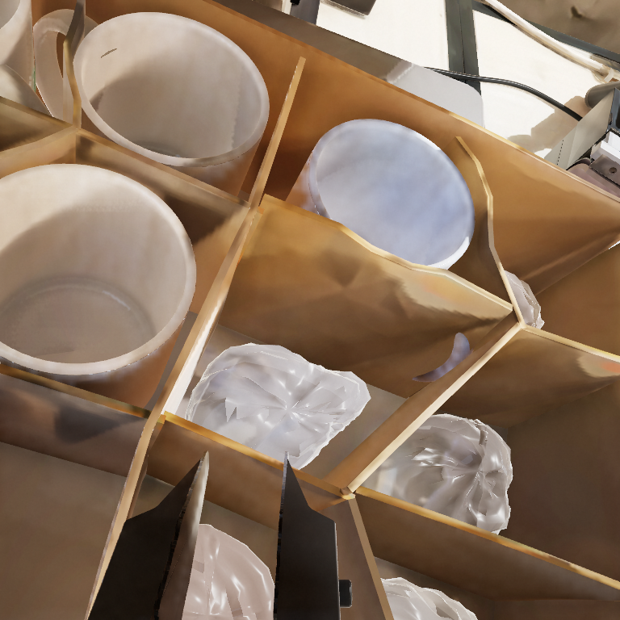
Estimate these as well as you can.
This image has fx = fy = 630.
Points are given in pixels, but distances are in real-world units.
pixel x=594, y=134 distance from pixel x=119, y=148 ... 48.6 centimetres
measured depth of the white power cord at x=573, y=55 ... 78.6 centimetres
lens-to-pixel x=119, y=148 distance ... 23.9 centimetres
estimated depth of pixel x=605, y=406 ... 31.2 centimetres
more remote of pixel x=594, y=134 and pixel x=8, y=341 ... Pixel x=594, y=134
dist the white power cord at x=573, y=55 to pixel x=291, y=127 ... 60.6 centimetres
pixel x=55, y=224 depth (from camera) ... 26.8 centimetres
